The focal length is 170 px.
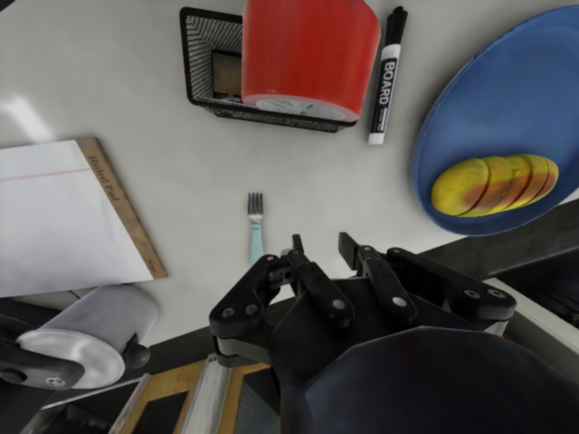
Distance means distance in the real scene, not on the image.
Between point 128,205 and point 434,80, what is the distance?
1.365 feet

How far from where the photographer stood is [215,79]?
181mm

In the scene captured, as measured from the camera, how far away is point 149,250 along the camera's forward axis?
258mm

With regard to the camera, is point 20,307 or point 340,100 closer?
point 340,100

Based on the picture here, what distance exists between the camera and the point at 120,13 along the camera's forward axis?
0.16 m

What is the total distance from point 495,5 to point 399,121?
12.7 cm

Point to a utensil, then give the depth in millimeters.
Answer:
(257,247), 261 millimeters

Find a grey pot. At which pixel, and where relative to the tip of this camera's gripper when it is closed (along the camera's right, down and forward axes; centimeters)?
(114,306), offset (-29.5, 11.2, 8.2)

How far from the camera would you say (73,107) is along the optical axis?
0.623 feet

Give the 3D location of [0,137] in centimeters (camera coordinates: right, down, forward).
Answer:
(-34.4, -9.4, 19.9)

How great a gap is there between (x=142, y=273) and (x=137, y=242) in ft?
0.20

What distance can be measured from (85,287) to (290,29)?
0.47 meters

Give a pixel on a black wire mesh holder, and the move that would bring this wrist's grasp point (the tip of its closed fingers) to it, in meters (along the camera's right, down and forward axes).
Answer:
(202, 14), offset (-0.093, -0.171, -0.051)

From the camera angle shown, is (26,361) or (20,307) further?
(20,307)

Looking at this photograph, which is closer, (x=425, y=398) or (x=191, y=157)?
(x=425, y=398)

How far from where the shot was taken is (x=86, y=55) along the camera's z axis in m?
0.17

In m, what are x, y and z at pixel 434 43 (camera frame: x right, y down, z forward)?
(0.157, -0.187, 0.180)

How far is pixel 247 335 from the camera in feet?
0.23

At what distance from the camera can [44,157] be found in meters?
0.20

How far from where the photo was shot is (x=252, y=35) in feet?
0.33
